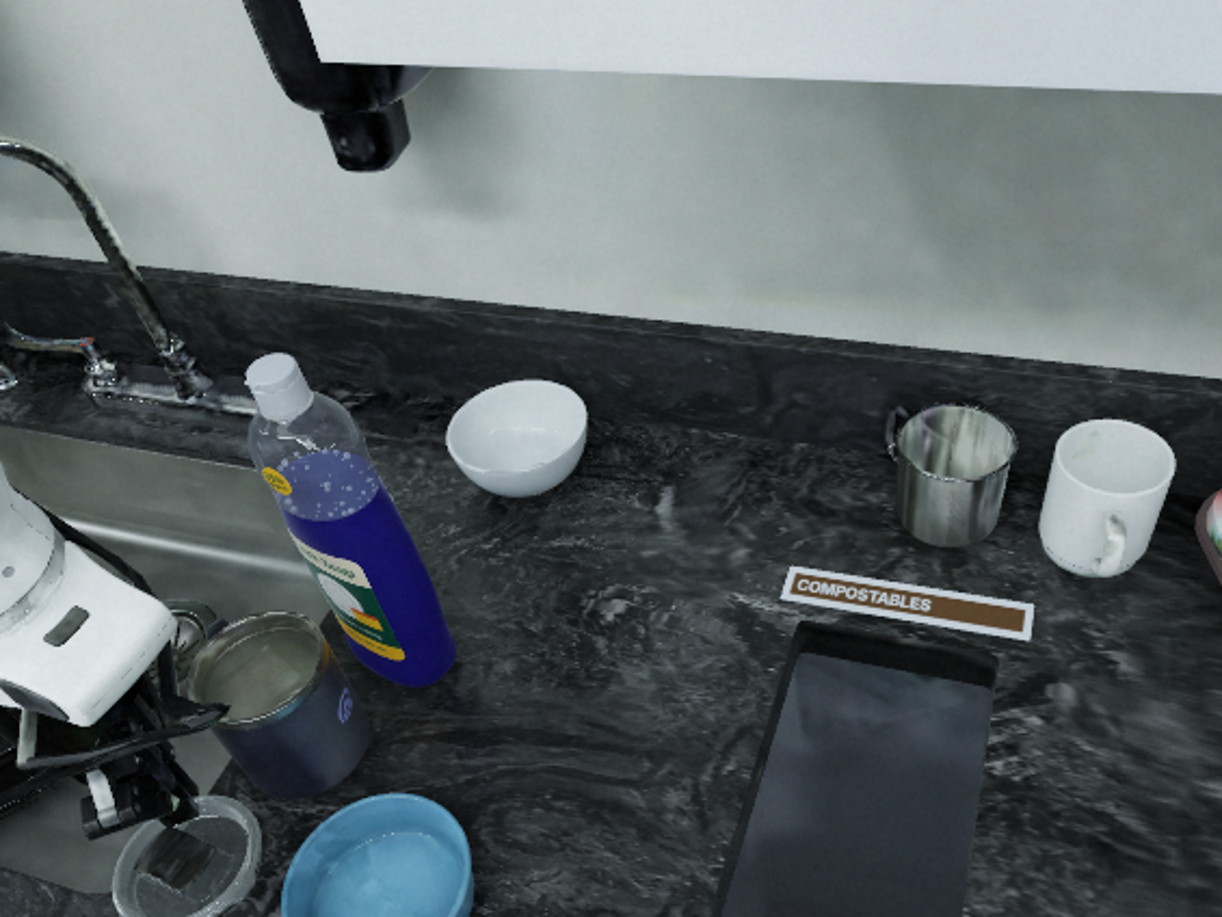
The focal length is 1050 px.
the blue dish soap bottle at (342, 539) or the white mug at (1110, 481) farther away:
the white mug
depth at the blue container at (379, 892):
667mm
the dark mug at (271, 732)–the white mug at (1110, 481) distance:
619mm
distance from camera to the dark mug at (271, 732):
660mm
